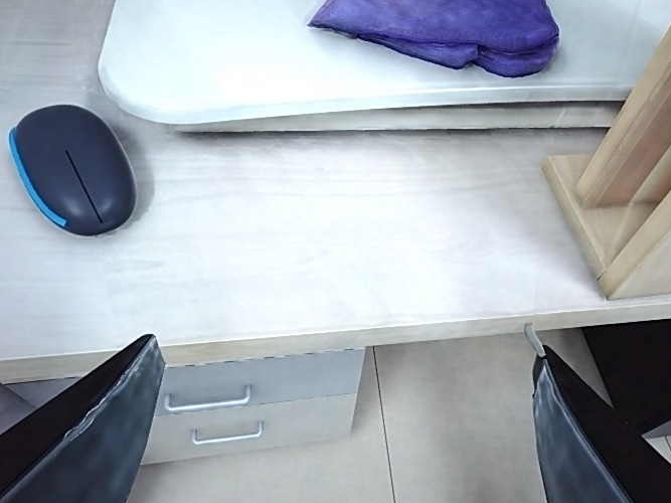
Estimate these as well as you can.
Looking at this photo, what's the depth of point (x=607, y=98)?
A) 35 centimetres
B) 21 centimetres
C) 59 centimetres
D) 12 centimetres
A

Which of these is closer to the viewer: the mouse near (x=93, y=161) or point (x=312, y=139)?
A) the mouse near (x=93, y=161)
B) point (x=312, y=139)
A

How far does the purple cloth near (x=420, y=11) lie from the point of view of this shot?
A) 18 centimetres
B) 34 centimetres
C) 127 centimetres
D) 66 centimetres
B

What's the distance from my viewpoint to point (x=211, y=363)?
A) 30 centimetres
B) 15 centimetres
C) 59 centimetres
C

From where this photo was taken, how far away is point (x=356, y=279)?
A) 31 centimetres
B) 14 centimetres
A

